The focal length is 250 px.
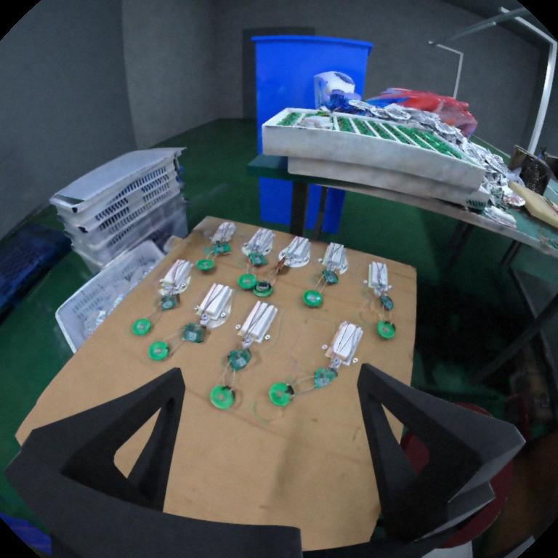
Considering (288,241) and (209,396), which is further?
(288,241)

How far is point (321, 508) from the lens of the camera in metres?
0.178

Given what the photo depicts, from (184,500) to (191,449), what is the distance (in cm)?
6.2

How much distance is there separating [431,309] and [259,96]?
1419mm

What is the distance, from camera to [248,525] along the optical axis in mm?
28

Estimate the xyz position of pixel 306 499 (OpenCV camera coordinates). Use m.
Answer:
(0.028, 0.222, 0.185)

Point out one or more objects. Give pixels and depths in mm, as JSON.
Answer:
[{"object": "white plastic crate", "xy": [117, 196], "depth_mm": 815}]

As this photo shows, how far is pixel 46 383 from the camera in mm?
739

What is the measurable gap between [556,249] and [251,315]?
64.1 centimetres

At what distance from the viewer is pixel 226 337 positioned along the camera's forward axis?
1.075 feet

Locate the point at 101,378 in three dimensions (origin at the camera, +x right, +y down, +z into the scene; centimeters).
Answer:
(-24.0, 13.5, 26.4)

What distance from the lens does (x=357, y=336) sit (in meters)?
0.320

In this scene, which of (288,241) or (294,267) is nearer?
(294,267)

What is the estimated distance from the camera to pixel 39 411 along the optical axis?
20.6 cm

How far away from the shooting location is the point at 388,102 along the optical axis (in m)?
0.687

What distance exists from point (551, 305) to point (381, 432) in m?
0.895

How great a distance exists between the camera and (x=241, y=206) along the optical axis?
1.779 metres

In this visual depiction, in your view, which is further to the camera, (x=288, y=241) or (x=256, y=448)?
(x=288, y=241)
